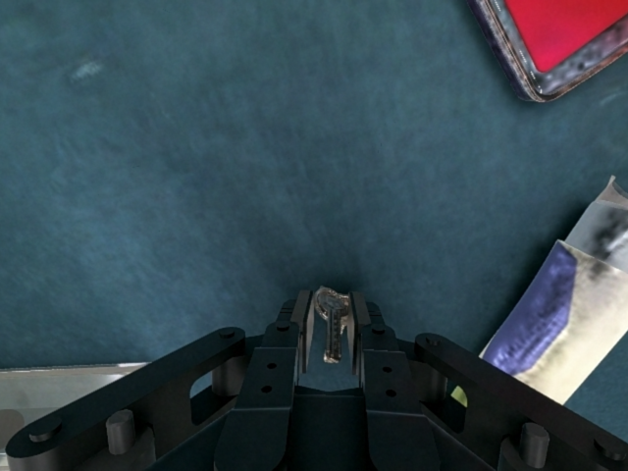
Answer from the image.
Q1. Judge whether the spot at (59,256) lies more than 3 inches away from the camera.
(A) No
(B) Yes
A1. B

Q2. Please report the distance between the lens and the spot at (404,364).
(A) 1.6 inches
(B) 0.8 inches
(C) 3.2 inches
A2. C

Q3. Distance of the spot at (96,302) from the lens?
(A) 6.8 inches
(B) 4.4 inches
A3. A

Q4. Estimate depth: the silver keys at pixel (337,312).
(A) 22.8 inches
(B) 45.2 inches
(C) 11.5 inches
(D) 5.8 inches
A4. D

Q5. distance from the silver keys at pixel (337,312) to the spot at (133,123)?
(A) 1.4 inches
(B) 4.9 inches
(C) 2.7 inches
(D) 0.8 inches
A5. B

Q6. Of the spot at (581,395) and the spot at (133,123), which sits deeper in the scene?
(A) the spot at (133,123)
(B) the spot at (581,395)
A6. B

